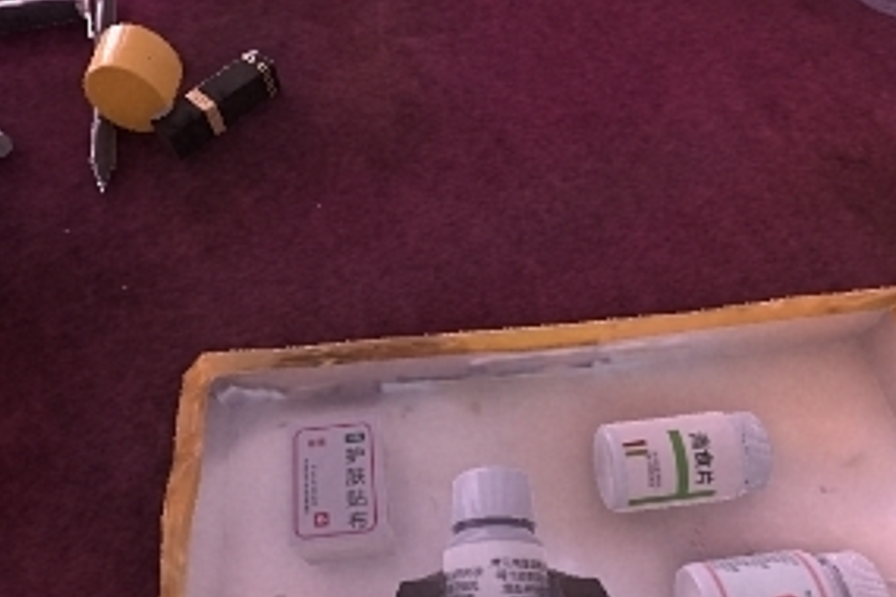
Input: Figure out whether the small white medicine box at (x=350, y=526) or the yellow round container at (x=161, y=58) is nearer the camera.
Output: small white medicine box
Input: What's your best estimate of how long the small white medicine box at (x=350, y=526) is in inches? Leave out the unit.
Output: 2
Input: Would a ruler show the small white medicine box at (x=350, y=526) as wider than 2in? True or false?
Output: False.
